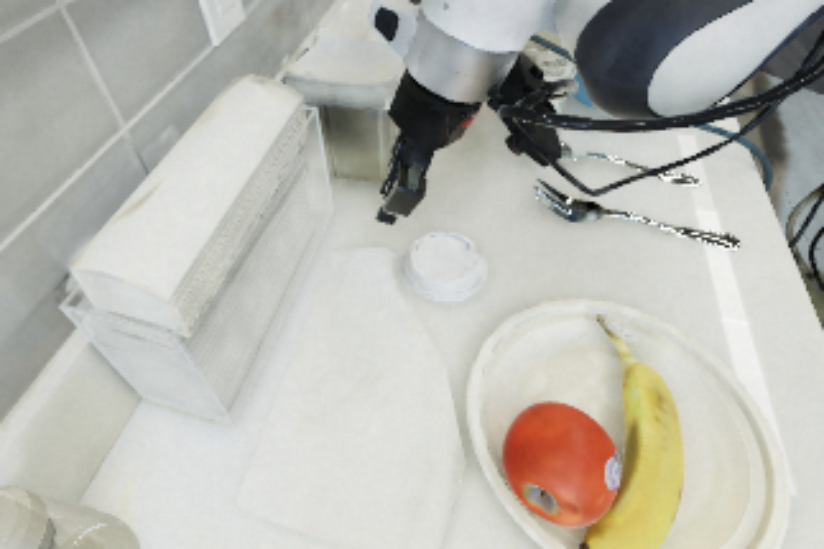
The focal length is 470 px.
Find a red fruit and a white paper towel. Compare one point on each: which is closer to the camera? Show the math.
Red fruit: at (554, 478), depth ≈ 30.7 cm
White paper towel: at (353, 368), depth ≈ 44.3 cm
Comparison: 30.7 < 44.3
Closer to the camera: red fruit
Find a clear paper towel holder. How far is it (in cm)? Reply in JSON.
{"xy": [302, 187], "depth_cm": 48.2}
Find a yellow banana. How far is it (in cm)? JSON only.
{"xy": [654, 453], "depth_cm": 34.0}
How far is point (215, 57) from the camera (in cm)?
50.4
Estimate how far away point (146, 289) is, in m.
0.29
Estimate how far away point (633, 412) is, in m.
0.37
